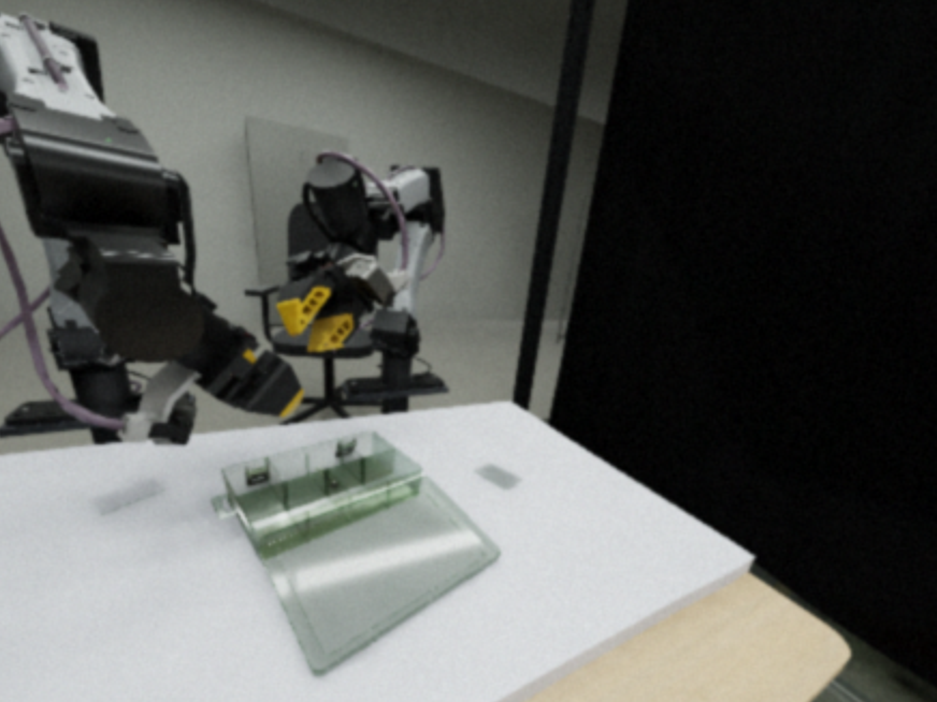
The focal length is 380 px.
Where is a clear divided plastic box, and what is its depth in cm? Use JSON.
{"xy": [338, 593], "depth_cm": 32.6}
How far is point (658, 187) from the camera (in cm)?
138.6
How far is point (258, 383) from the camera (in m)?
0.367
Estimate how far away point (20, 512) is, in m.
0.396
